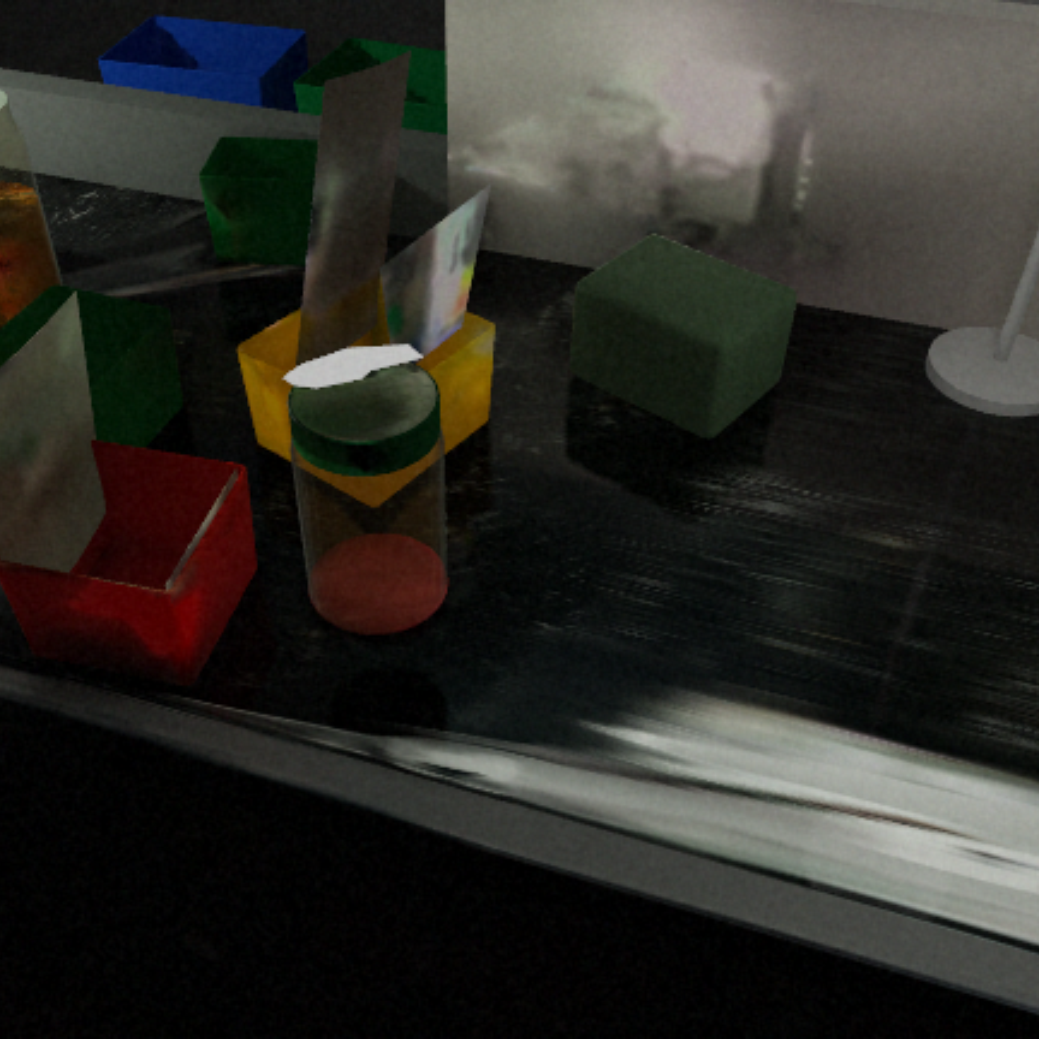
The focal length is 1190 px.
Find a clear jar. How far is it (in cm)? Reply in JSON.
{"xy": [381, 547], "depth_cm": 71.3}
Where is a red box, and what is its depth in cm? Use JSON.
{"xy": [155, 559], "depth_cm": 81.6}
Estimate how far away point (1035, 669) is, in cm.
74.7
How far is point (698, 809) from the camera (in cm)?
67.2
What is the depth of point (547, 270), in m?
1.104
